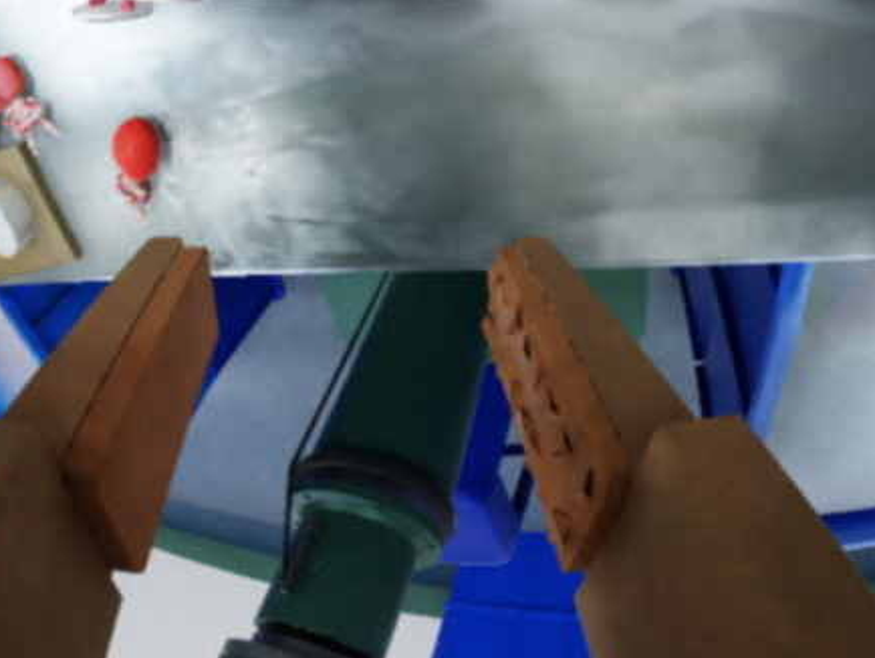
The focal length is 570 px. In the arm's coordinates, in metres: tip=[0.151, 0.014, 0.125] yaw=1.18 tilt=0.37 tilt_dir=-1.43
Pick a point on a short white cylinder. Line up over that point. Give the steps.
Short white cylinder: at (3, 233)
Going straight down, the gripper lands at: (471, 56)
Error right in the picture ~ -0.194 m
Error up in the picture ~ -0.085 m
Picture right, in the arm's axes = (cos(yaw), sin(yaw)) = (cos(1.18), sin(1.18)) = (0.381, 0.925)
Picture up, in the arm's axes = (-sin(yaw), cos(yaw)) = (-0.925, 0.381)
Move = error right * picture right + error up * picture up = -0.194 * (0.381, 0.925) + (-0.085) * (-0.925, 0.381) = (0.005, -0.212) m
Target = tip + move = (0.151, 0.014) + (0.005, -0.212) = (0.156, -0.198) m
Distance to move = sqrt(0.005**2 + (-0.212)**2) = 0.212 m
Lined up before moving (within 0.02 m)? 0.212 >= 0.02, so no
